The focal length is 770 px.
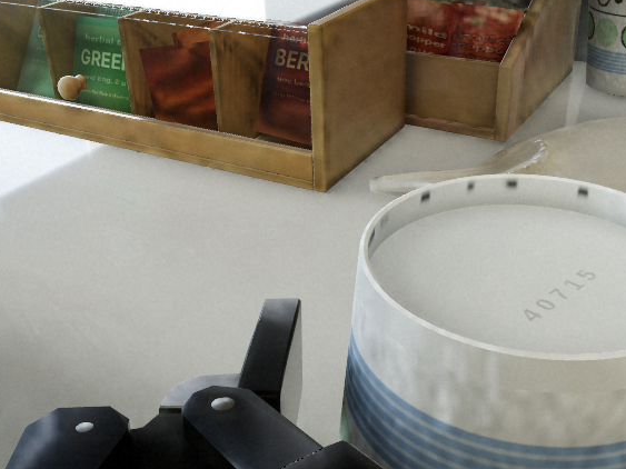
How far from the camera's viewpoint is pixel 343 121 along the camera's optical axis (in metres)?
0.439

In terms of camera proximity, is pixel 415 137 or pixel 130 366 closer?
pixel 130 366

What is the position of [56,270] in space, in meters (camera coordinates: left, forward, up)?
(0.126, 0.381, -0.018)

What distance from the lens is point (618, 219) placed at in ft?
0.496

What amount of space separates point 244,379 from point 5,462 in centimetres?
18.5

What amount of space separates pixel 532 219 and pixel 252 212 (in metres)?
0.282

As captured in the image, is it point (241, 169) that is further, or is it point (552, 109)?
point (552, 109)

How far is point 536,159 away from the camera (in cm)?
44.3

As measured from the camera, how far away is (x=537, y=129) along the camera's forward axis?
513mm

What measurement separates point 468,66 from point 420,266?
1.224ft

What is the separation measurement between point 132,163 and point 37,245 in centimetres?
10.3

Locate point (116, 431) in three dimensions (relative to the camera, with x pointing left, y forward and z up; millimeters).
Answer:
(27, 107, -27)

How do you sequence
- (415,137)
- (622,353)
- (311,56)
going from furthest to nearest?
(415,137), (311,56), (622,353)

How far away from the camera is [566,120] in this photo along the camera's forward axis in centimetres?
52.5

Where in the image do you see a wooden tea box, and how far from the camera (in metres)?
(198, 85), 0.453 metres

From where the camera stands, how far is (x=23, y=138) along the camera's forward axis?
534 millimetres

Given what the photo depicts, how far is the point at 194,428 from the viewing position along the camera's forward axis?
10.7cm

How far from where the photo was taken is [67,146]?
519mm
